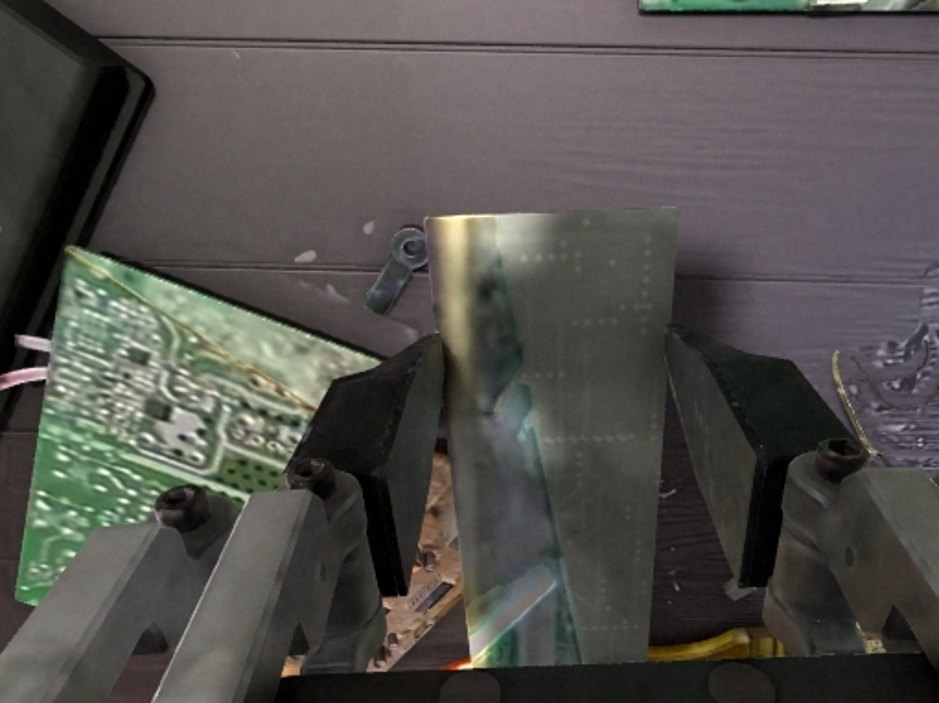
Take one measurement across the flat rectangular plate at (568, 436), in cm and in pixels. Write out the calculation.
Actual span ≈ 4.5 cm
Edges: (447, 442), (662, 433)
Span in pixels = √((662 − 447)² + (442 − 433)²) = 215 px
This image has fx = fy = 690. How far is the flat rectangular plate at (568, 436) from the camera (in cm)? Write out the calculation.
Distance from the camera = focal length × actual span / span in pixels = 690 × 4.5 / 215 = 14.4 cm
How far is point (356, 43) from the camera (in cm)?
18.8
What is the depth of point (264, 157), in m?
0.201
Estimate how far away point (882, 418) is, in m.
0.238
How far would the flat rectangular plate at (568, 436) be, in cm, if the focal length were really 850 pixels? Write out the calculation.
Distance from the camera = focal length × actual span / span in pixels = 850 × 4.5 / 215 = 17.8 cm
